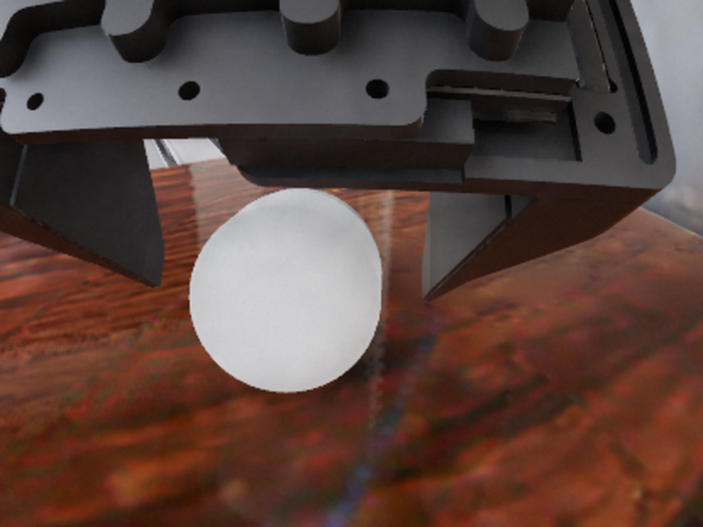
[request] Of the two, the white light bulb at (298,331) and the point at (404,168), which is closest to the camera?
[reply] The point at (404,168).
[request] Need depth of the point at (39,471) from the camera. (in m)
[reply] 0.107 m.
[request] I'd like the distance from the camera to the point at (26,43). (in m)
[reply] 0.054 m.
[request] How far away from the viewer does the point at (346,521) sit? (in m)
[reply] 0.106 m.
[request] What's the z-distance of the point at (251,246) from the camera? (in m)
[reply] 0.108 m.
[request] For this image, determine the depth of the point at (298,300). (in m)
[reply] 0.108 m.
